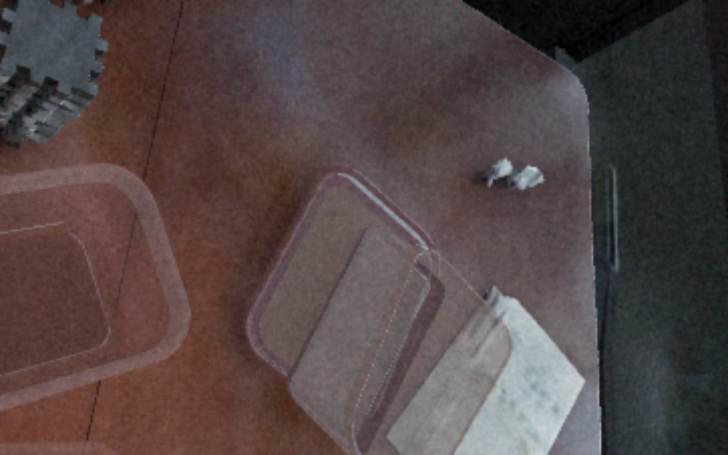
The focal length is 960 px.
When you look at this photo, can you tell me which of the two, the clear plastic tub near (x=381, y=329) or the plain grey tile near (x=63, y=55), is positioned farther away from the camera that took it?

The clear plastic tub.

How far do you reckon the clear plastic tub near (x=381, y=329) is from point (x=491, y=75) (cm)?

About 34.5 centimetres.

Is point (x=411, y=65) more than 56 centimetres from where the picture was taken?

Yes.

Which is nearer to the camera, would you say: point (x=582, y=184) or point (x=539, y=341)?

Point (x=539, y=341).

